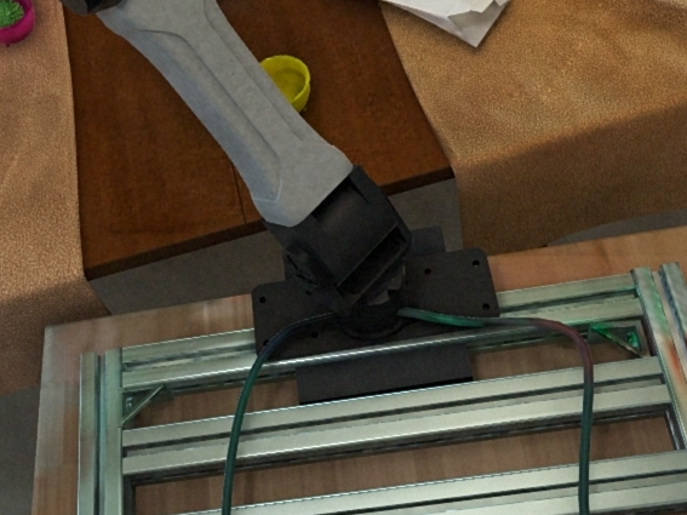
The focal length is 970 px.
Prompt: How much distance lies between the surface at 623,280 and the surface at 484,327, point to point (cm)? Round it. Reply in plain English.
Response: The real-world distance between the surface at 623,280 and the surface at 484,327 is approximately 12 centimetres.

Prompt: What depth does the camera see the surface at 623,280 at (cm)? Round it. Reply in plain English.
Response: The estimated depth of the surface at 623,280 from the camera is 80 centimetres.

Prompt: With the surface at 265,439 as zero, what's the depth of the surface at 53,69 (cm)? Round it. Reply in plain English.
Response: In this image, the surface at 53,69 is behind the surface at 265,439 by roughly 20 centimetres.

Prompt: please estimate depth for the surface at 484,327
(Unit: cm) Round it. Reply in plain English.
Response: The surface at 484,327 appears at a camera distance of 79 centimetres.

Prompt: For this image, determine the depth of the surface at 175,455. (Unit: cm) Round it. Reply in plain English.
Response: Looking through the camera, the surface at 175,455 is about 77 centimetres away.

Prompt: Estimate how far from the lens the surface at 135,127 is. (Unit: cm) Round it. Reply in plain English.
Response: Relative to the camera, the surface at 135,127 sits at a depth of 92 centimetres.

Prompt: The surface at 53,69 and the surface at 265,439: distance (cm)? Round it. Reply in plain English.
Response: As the crow flies, the surface at 53,69 to the surface at 265,439 is 45 centimetres.

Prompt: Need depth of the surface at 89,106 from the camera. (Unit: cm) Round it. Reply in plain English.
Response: The range from the camera to the surface at 89,106 is 94 centimetres.

